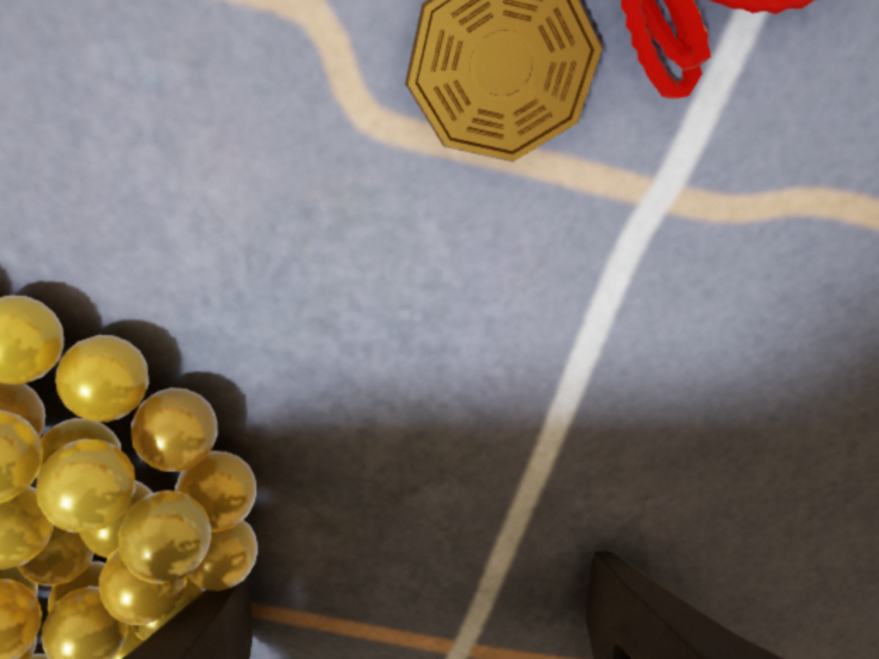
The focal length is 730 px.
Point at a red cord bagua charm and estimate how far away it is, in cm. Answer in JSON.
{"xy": [513, 83], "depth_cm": 8.2}
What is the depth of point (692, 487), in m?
0.113
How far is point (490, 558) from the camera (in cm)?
11.8
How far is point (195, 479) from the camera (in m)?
0.099
